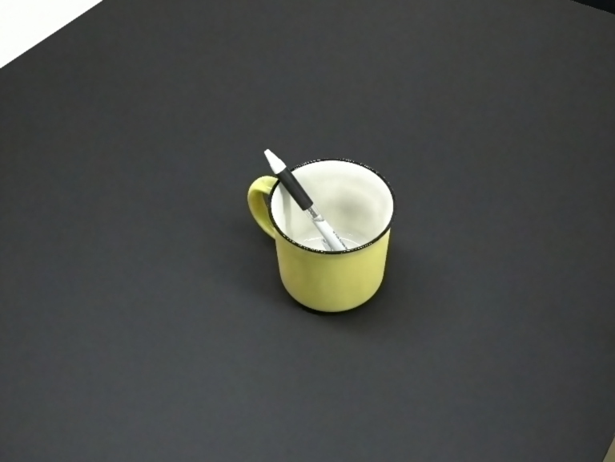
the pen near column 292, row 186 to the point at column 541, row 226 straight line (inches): 9.1
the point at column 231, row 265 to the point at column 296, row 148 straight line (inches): 6.0
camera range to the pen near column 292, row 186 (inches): 22.8
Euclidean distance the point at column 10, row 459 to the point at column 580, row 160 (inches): 21.5
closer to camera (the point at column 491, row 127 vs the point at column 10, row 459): point at column 10, row 459
